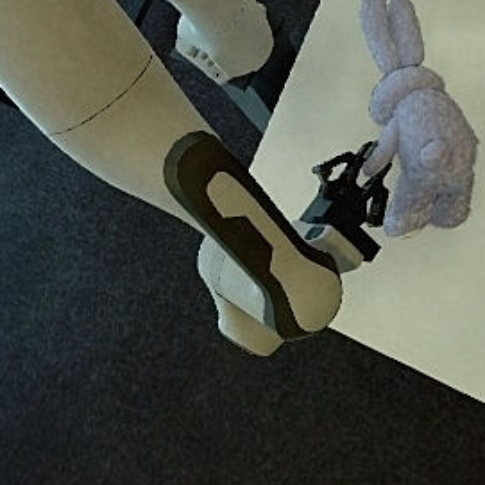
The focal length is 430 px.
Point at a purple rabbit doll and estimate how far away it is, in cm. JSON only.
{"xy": [423, 181], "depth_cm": 59.8}
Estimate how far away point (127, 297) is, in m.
1.78
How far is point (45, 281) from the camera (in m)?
1.91
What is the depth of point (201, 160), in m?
0.33
